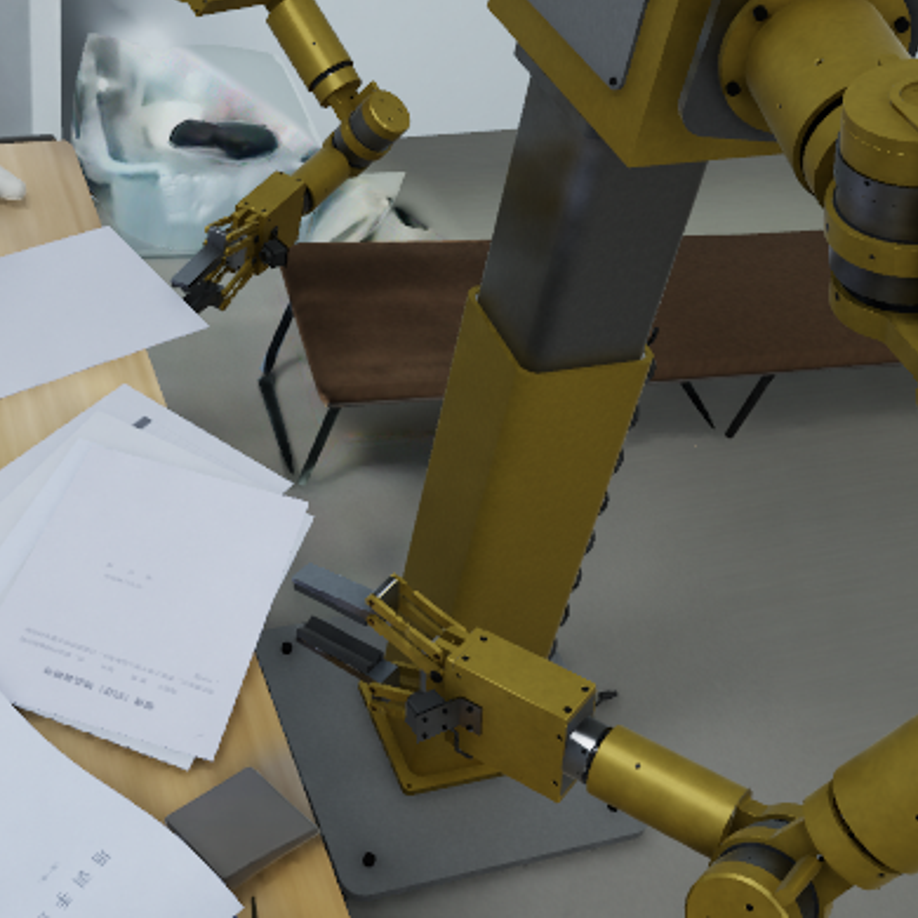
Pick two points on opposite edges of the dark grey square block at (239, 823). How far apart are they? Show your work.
True span ≈ 6.8 cm
Opposite edges: (215, 786), (267, 865)
Span in the image = sqrt((267 - 215)^2 + (865 - 786)^2) = 95 px
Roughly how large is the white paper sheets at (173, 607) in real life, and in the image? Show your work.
True span ≈ 21.1 cm
Opposite edges: (31, 554), (258, 639)
Span in the image = sqrt((258 - 31)^2 + (639 - 554)^2) = 242 px
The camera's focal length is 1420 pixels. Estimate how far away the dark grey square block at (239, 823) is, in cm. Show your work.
Depth = focal length * true span / span in the image = 1420 * 6.8 / 95 = 101.6 cm
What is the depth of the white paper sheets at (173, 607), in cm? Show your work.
Depth = focal length * true span / span in the image = 1420 * 21.1 / 242 = 123.8 cm
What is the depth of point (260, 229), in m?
1.605
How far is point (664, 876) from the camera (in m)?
1.887
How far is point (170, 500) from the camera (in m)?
1.287
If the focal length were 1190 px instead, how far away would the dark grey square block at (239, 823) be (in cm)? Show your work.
Depth = focal length * true span / span in the image = 1190 * 6.8 / 95 = 85.2 cm
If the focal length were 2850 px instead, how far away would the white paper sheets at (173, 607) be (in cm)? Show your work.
Depth = focal length * true span / span in the image = 2850 * 21.1 / 242 = 248.5 cm
